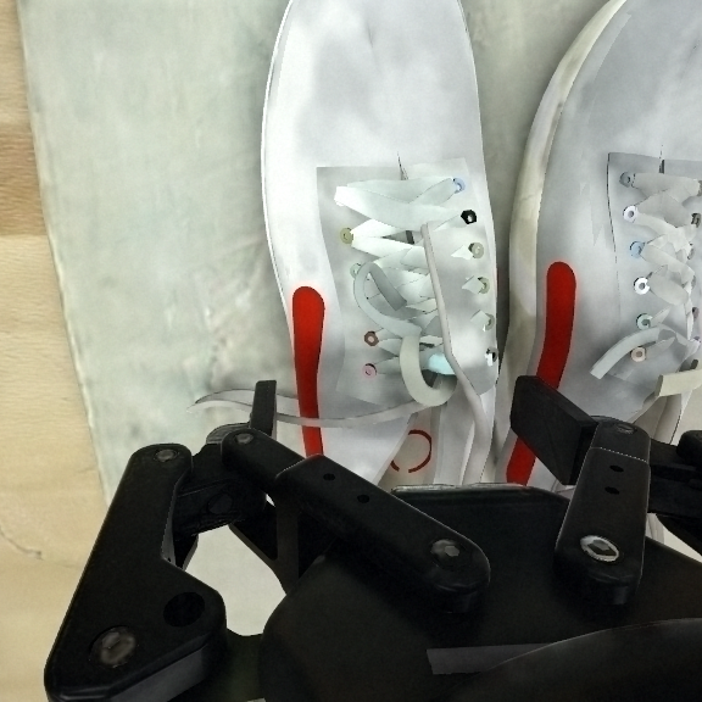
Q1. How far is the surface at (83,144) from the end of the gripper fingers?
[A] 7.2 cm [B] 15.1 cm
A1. B

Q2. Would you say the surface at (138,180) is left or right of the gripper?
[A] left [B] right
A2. A

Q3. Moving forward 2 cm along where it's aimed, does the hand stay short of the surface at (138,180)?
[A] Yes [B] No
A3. A

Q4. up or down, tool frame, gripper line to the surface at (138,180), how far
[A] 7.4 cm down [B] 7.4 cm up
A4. B

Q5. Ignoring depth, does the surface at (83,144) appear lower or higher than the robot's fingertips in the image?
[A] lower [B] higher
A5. B

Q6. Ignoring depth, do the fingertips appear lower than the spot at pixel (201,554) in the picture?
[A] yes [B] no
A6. B

